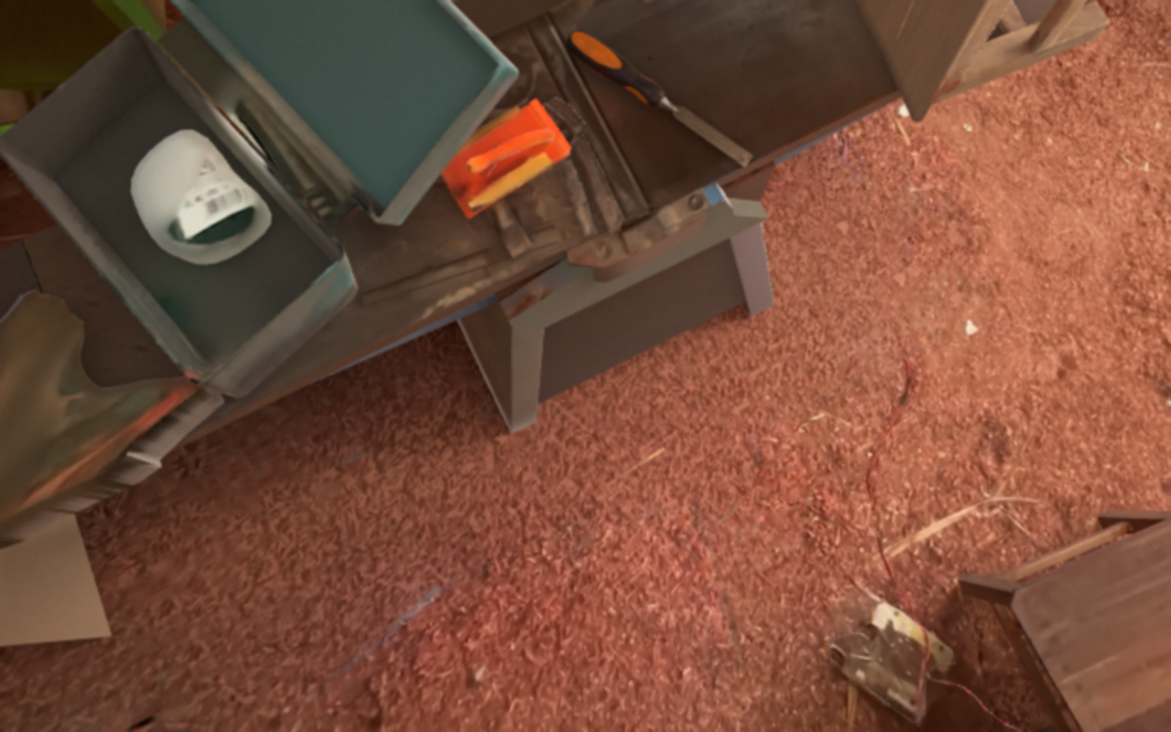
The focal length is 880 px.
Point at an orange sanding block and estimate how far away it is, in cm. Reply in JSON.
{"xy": [540, 147], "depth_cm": 105.2}
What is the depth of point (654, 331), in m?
1.657
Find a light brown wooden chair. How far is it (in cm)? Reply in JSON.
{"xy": [935, 38], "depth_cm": 96.2}
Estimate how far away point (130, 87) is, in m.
1.095
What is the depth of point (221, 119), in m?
1.002
